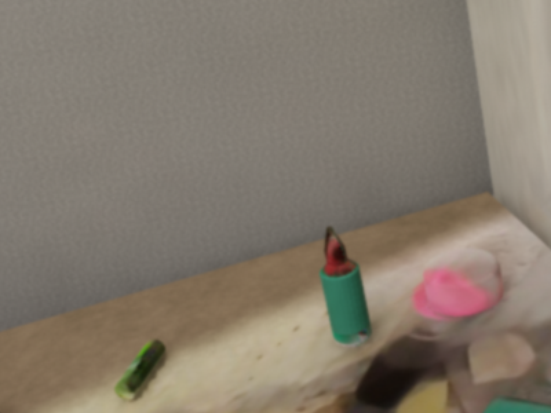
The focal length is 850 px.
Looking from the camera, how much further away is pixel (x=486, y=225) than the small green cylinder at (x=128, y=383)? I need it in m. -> 0.179 metres farther.
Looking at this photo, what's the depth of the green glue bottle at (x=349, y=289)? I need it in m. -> 0.877 metres from the camera.
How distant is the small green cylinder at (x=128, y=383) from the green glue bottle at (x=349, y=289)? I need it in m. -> Just about 0.258 metres.
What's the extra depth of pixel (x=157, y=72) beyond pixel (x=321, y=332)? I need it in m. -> Approximately 0.145 metres.
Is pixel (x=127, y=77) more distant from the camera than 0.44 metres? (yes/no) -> yes
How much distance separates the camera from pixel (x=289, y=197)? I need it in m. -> It's roughly 1.187 metres from the lens.
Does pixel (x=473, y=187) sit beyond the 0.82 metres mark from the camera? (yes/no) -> yes
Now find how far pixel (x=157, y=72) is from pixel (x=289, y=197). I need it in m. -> About 0.251 metres, straight-line.
